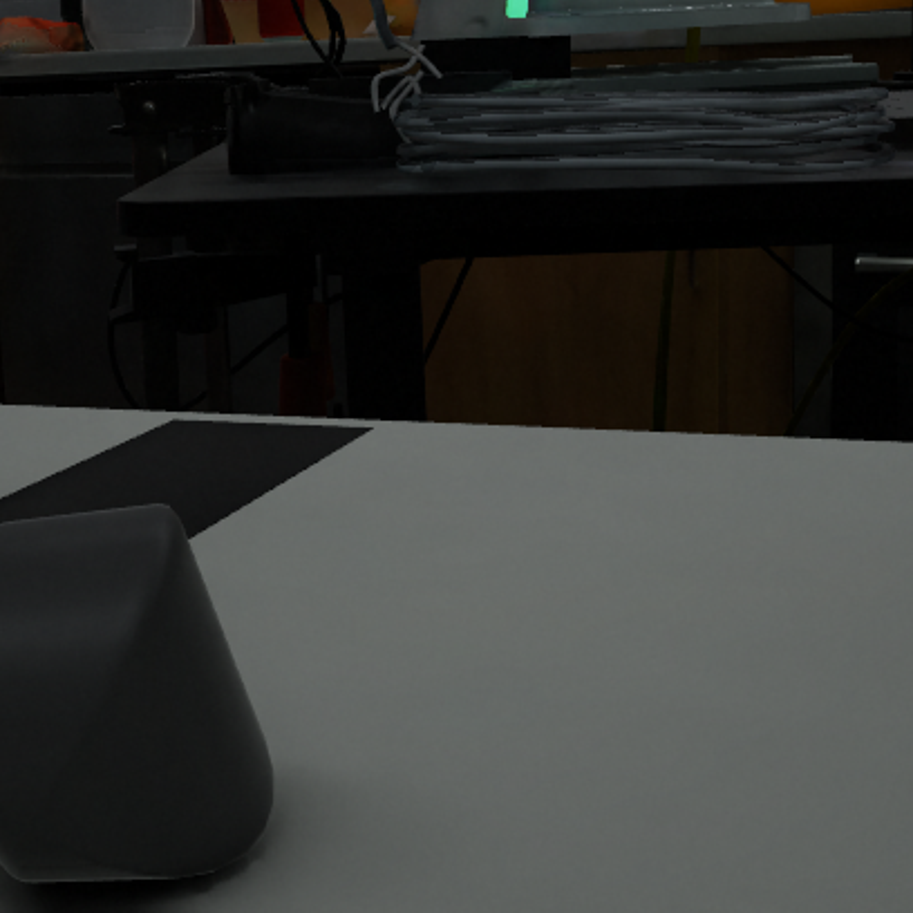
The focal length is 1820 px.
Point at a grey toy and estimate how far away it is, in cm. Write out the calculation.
Location: (52, 694)
Opposite edges: (60, 514), (106, 878)
Span in the image = sqrt((106 - 60)^2 + (878 - 514)^2) = 367 px
Actual span ≈ 3.5 cm
Distance from the camera = focal length * actual span / span in the image = 1820 * 3.5 / 367 = 17.4 cm
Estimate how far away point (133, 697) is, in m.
0.17
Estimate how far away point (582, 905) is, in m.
0.17
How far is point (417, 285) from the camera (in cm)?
103.3
